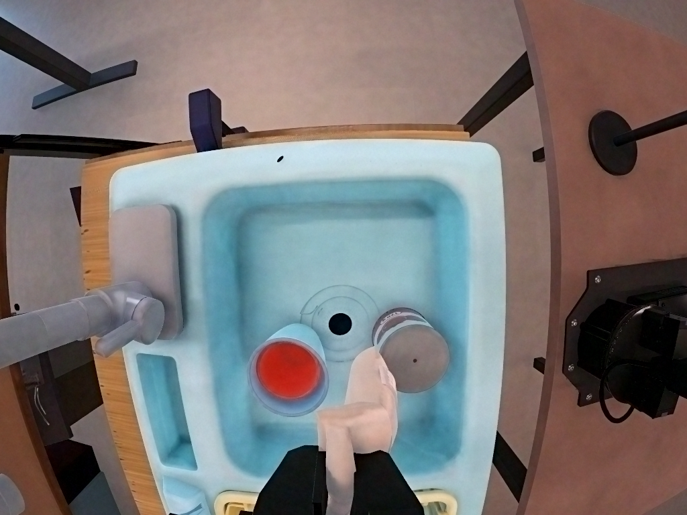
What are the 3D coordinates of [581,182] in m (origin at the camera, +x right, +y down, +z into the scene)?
(0.250, -0.079, 0.305)

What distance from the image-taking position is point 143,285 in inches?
7.80

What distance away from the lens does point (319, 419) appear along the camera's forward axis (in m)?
0.111

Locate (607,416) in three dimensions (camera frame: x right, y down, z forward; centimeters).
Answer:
(24.5, 14.8, 23.8)

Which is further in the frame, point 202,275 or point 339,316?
point 339,316

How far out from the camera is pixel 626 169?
293 millimetres

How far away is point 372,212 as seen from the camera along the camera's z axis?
26.2cm

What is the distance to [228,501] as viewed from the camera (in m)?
0.209

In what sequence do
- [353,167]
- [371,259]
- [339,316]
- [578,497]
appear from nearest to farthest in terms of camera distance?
[353,167] → [371,259] → [339,316] → [578,497]

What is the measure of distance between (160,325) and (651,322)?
1.281 ft

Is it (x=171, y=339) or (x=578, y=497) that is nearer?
(x=171, y=339)

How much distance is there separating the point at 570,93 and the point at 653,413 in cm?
33.2

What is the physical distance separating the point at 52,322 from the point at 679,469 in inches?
31.82

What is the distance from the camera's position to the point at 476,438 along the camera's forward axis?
8.27 inches

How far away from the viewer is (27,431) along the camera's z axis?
22.2cm

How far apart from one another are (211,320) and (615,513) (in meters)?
0.638

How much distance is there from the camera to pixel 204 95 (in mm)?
238

